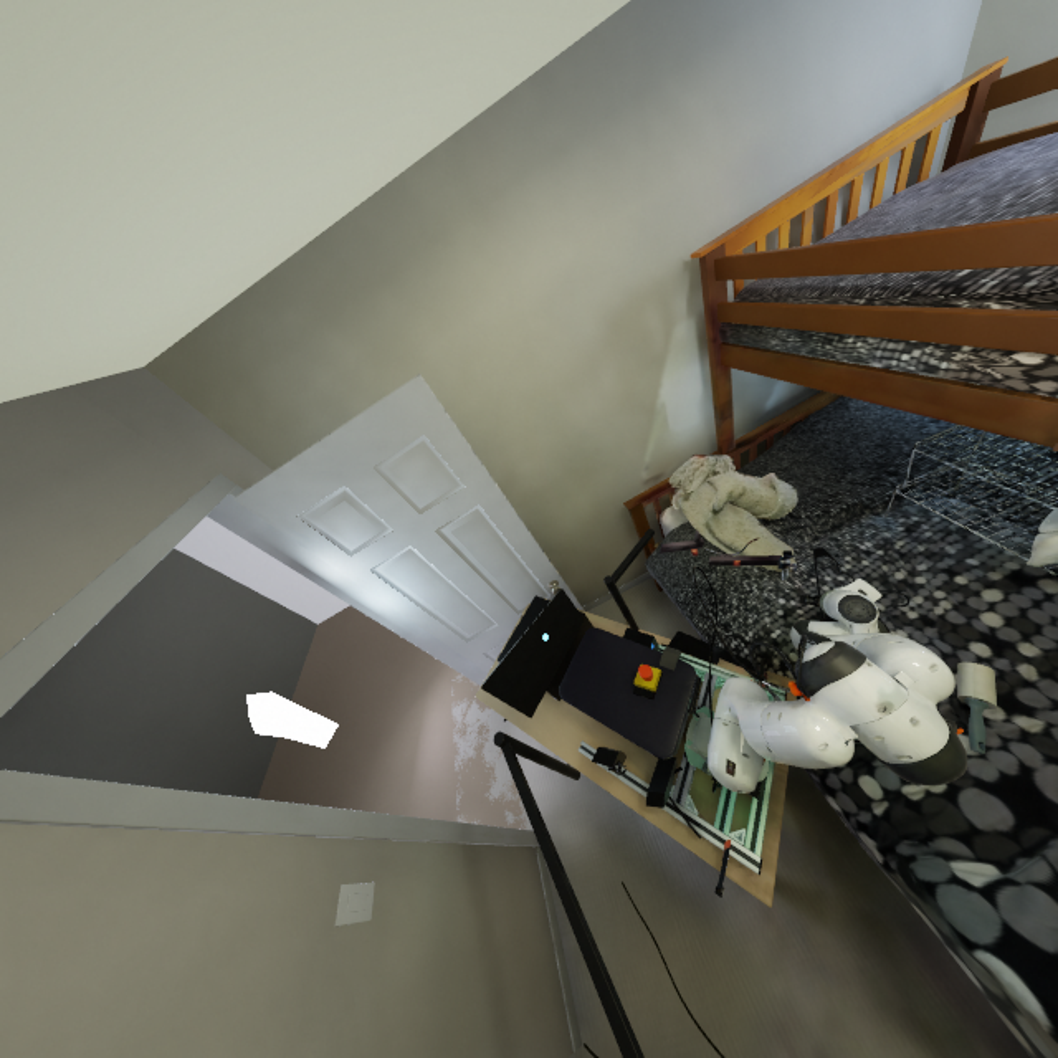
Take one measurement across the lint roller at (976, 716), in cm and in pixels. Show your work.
True size ≈ 23.4 cm
Edges: (976, 663), (976, 752)
Size in pixels = 752 - 663 = 89 px
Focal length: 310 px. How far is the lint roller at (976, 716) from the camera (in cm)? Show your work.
Depth = focal length * true size / size in pixels = 310 * 23.4 / 89 = 81.5 cm
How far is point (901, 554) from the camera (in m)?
1.160
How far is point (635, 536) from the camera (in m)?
2.144
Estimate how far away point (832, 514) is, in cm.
133.7
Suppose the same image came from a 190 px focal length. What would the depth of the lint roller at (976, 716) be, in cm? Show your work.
Depth = focal length * true size / size in pixels = 190 * 23.4 / 89 = 50.0 cm
